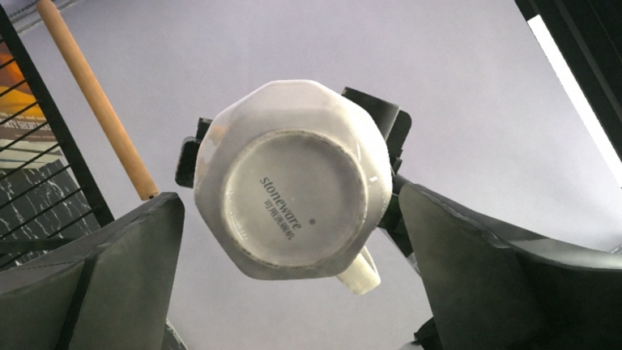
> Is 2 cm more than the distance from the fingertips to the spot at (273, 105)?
no
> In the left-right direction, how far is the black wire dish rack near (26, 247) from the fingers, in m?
That's 0.178 m left.
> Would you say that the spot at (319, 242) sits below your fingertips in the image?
Yes.
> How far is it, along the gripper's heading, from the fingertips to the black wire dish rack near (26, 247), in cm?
4.3 cm along the approach axis.
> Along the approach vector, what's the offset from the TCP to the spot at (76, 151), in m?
Close to 0.180 m.
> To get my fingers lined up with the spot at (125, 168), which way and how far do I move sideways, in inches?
6.7 in left.
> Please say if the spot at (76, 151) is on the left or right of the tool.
The answer is left.
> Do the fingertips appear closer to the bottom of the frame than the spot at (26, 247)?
No.
